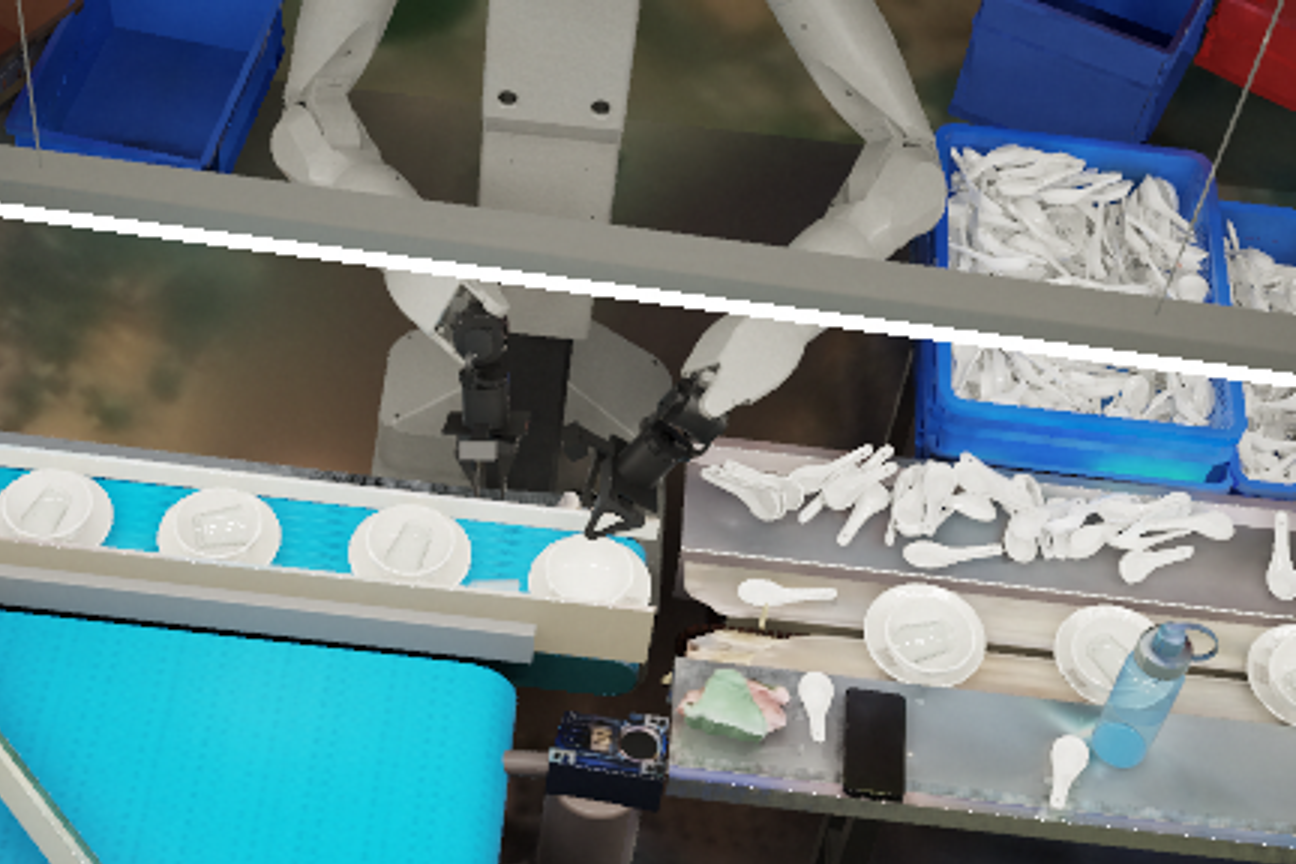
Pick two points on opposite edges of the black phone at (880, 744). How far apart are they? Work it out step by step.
Physical size ≈ 7.7 cm
Edges: (843, 744), (905, 744)
Size in pixels = 905 - 843 = 62 px
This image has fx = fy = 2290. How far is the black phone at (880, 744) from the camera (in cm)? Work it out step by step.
Distance = focal length * physical size / size in pixels = 2290 * 7.7 / 62 = 284.4 cm
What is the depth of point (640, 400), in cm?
383.7
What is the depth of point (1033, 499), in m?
3.104
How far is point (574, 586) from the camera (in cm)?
295.6
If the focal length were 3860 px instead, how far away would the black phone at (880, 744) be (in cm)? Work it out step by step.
Distance = focal length * physical size / size in pixels = 3860 * 7.7 / 62 = 479.4 cm
